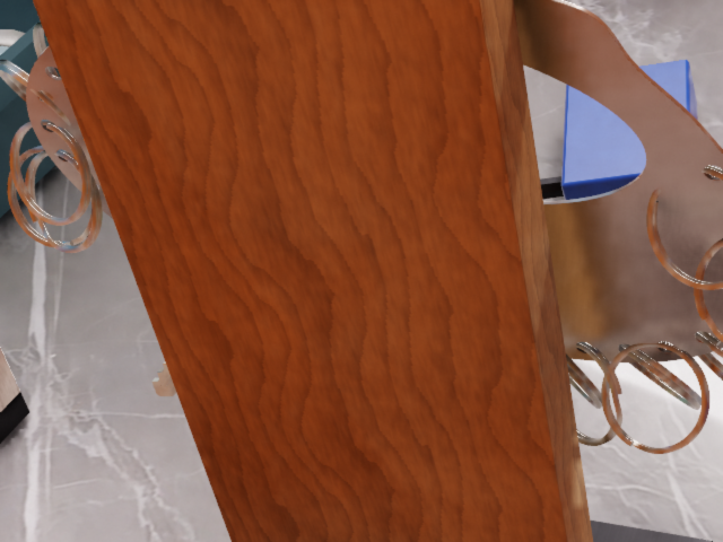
Find which of pixel (243,69) and pixel (630,338) lies farther from the camera.
1) pixel (630,338) 2) pixel (243,69)
1) pixel (630,338)
How long would a straight line from pixel (414,281) to pixel (243,69) be?
1) 99 millimetres 2) 57 millimetres 3) 173 millimetres
2) 57 millimetres
i need the depth for pixel (414,281)
1) 365 millimetres 2) 687 millimetres
1) 365 millimetres
Find the depth of pixel (170,484).
1) 1586 millimetres 2) 960 millimetres 3) 352 millimetres 4) 581 millimetres
4) 581 millimetres
